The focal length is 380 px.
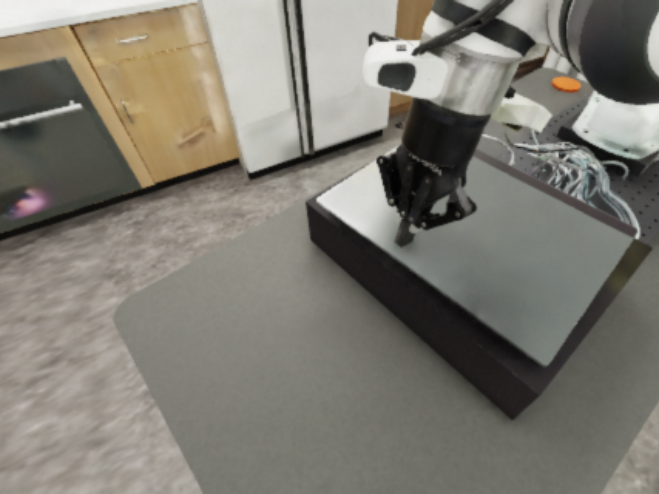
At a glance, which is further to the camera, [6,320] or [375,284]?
[6,320]

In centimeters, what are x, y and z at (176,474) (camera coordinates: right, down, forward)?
(-49.2, 73.8, 127.8)

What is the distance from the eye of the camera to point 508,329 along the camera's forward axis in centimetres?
39.0

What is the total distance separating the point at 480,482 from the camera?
423mm

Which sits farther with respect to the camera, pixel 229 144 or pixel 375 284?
pixel 229 144

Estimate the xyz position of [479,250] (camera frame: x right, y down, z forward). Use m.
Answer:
(0.184, 0.005, 0.459)

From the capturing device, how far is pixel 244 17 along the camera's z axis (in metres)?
1.52

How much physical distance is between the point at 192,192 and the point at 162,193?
15.6cm

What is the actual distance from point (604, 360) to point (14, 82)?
1944 mm

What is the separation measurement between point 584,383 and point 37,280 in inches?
82.99

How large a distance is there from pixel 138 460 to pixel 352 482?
3.884 feet

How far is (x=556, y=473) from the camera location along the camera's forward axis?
0.42 m

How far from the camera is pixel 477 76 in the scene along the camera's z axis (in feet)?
0.98

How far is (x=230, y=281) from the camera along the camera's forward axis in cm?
61.8

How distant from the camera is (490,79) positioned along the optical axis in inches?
11.80

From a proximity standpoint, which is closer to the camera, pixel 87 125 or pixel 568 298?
pixel 568 298

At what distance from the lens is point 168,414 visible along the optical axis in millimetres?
493
